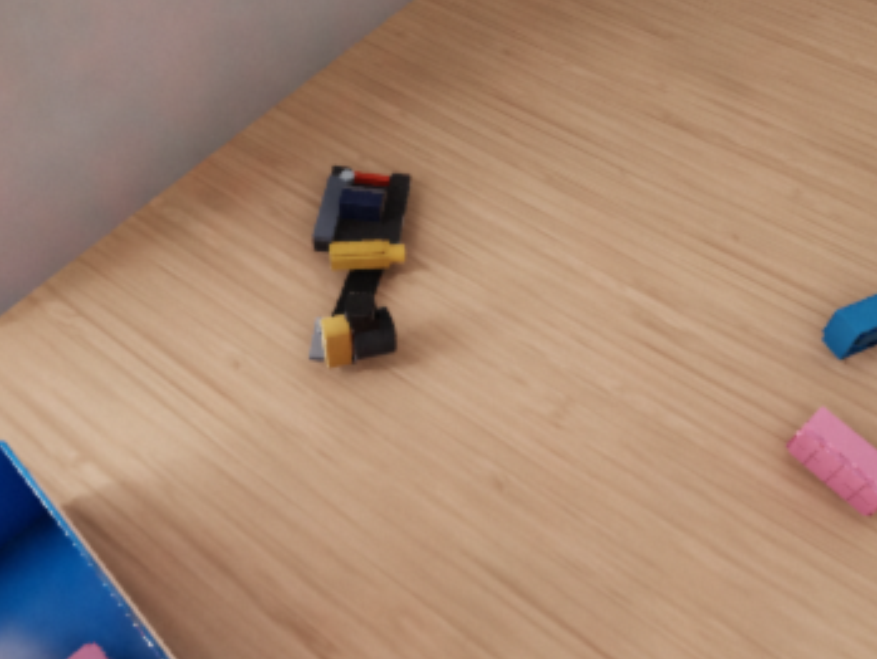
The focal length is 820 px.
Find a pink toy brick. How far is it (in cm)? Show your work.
Location: (863, 461)
Edge pixels: (828, 485), (866, 440)
Size in pixels = sqrt((866 - 828)**2 + (485 - 440)**2) = 59 px
Physical size ~ 1.8 cm
Depth = focal length * physical size / size in pixels = 820 * 1.8 / 59 = 25.0 cm
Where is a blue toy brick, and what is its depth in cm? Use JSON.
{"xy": [850, 340], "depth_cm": 28.0}
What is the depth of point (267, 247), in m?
0.31
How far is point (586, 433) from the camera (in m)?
0.27
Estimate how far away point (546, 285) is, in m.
0.30
